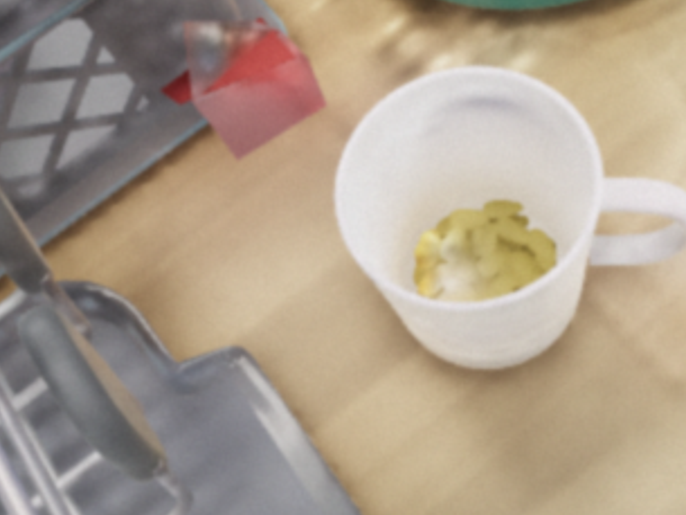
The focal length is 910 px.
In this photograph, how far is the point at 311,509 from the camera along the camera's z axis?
284mm

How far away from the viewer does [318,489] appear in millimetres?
286

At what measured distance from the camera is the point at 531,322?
0.259 metres

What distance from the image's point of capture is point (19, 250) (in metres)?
0.228

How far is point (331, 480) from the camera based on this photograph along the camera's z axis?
287mm

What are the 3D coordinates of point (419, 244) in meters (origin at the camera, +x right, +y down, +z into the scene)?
(0.027, -0.004, 0.313)

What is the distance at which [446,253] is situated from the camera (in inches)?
12.15

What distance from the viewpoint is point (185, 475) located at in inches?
11.69

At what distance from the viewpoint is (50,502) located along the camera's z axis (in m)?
0.233
